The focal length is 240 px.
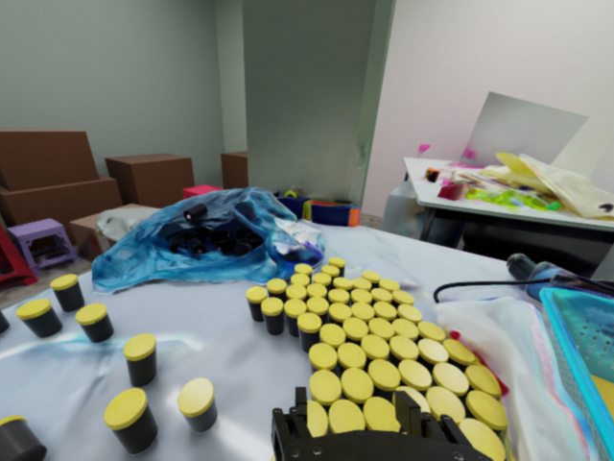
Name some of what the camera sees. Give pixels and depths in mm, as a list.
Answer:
- white plastic bag (501, 341): 276 mm
- capped tube (190, 400): 211 mm

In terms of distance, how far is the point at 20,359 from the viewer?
274 mm

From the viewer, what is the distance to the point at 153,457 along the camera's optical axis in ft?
0.69

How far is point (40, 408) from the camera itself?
0.759 feet

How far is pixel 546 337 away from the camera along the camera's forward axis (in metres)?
0.27

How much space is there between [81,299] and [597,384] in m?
0.74

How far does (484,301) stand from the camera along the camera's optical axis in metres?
0.34

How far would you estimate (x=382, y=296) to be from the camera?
14.64 inches

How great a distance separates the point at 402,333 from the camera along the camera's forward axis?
309mm

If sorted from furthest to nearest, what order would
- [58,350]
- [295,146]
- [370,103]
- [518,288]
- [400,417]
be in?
[295,146] > [370,103] > [518,288] > [58,350] > [400,417]

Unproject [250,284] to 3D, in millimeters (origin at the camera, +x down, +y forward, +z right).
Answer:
(105, 451, -112)

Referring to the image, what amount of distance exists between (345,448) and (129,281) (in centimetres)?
46.3

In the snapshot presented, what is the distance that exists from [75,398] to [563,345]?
51.9 cm

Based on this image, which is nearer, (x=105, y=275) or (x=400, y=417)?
(x=400, y=417)

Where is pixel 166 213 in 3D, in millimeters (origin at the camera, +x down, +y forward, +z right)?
(-39, 525, -330)

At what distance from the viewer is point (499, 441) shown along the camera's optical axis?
0.21 meters

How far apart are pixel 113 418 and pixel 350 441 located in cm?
21.5

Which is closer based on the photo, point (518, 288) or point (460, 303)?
point (460, 303)
